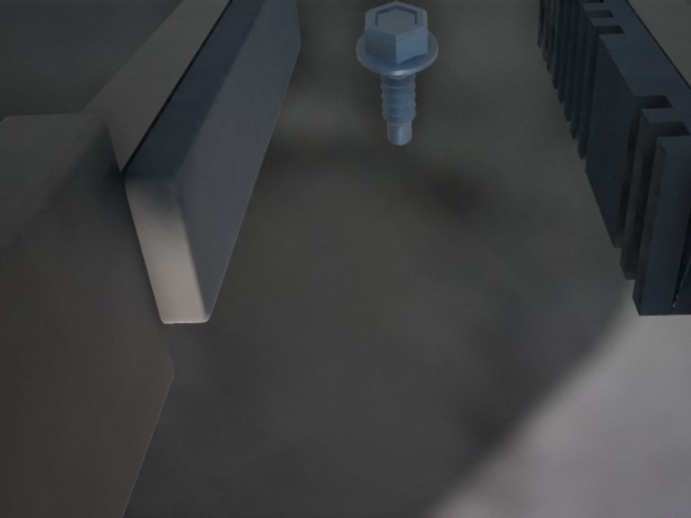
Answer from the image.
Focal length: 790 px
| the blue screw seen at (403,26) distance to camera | 98 mm. |
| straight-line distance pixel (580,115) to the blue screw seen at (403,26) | 36 mm. |
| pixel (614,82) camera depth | 56 mm. |
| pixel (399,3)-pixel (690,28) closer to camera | Pixel (690,28). |
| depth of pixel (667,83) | 52 mm. |
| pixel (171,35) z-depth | 67 mm. |
